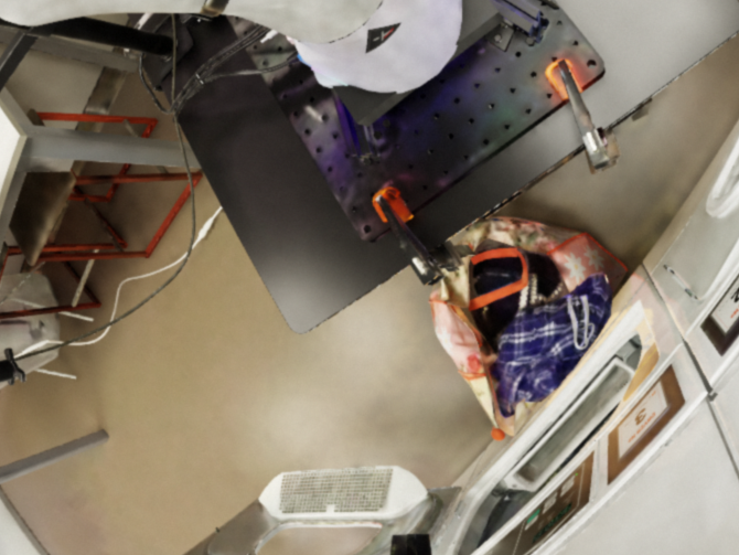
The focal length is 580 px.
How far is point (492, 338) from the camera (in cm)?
141.6
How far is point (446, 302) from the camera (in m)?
1.331
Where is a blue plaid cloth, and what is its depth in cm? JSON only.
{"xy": [537, 373], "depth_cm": 125.8}
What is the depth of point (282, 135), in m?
0.649
